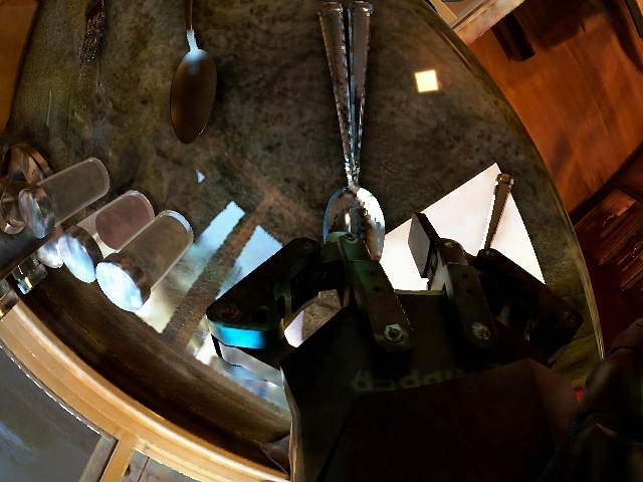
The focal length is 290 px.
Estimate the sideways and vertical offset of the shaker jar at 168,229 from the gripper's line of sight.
Left: 164 millimetres, down: 22 millimetres
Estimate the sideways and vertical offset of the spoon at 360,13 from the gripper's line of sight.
Left: 16 millimetres, up: 129 millimetres
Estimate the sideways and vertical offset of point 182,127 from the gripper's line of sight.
Left: 136 millimetres, up: 57 millimetres
